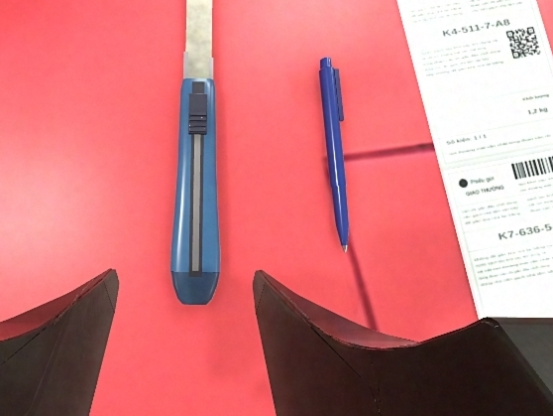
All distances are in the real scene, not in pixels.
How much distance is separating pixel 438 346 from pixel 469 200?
250 mm

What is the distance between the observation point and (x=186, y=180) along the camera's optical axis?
206 millimetres

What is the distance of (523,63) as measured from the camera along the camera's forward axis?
11.80 inches

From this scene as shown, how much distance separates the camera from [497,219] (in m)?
0.281

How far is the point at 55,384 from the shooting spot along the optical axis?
0.075 metres

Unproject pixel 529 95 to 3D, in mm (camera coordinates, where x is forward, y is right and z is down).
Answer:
(299, 165, -82)

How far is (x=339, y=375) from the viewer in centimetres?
7.5

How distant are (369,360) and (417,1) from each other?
29.2 centimetres

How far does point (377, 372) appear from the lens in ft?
0.205

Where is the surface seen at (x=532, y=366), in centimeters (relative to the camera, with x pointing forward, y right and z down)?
(3.9, 2.2, 1.5)

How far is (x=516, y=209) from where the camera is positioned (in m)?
0.286

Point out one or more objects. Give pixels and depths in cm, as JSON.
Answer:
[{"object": "blue pen", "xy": [332, 120], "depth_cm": 24.6}, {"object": "blue utility knife", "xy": [201, 258], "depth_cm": 20.5}, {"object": "white shipping label strip", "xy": [513, 262], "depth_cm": 28.2}]

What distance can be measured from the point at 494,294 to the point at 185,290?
0.210 meters

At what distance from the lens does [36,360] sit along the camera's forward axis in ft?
0.213
